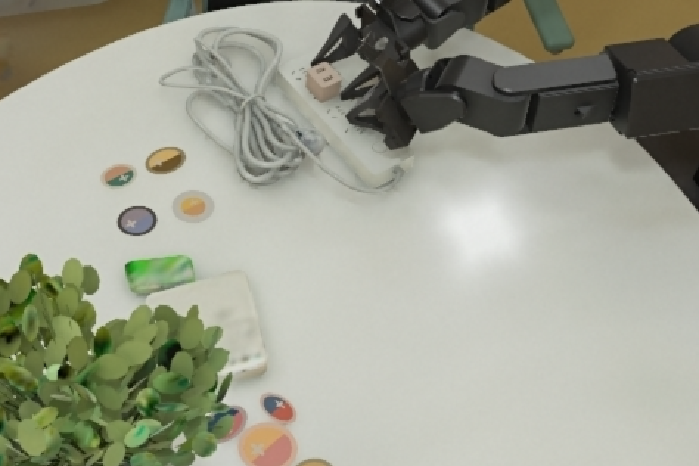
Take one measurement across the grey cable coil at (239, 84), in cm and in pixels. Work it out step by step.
Physical size ≈ 21.6 cm
Edge pixels: (197, 36), (303, 158)
Apparent size = sqrt((303 - 197)^2 + (158 - 36)^2) = 162 px
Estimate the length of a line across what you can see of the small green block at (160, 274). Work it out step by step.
Physical size ≈ 8.2 cm
Edge pixels: (127, 278), (192, 271)
Apparent size = sqrt((192 - 127)^2 + (278 - 271)^2) = 65 px
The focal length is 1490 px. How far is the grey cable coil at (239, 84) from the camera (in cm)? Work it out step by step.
Distance from the camera = focal length * physical size / apparent size = 1490 * 21.6 / 162 = 198.7 cm
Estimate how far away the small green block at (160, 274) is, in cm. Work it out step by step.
Distance from the camera = focal length * physical size / apparent size = 1490 * 8.2 / 65 = 188.0 cm
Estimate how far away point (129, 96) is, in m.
2.025
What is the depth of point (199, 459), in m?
1.725
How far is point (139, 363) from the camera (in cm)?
133.9
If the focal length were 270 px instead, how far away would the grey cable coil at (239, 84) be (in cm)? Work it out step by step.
Distance from the camera = focal length * physical size / apparent size = 270 * 21.6 / 162 = 36.0 cm
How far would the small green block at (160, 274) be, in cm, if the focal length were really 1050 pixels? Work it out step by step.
Distance from the camera = focal length * physical size / apparent size = 1050 * 8.2 / 65 = 132.5 cm
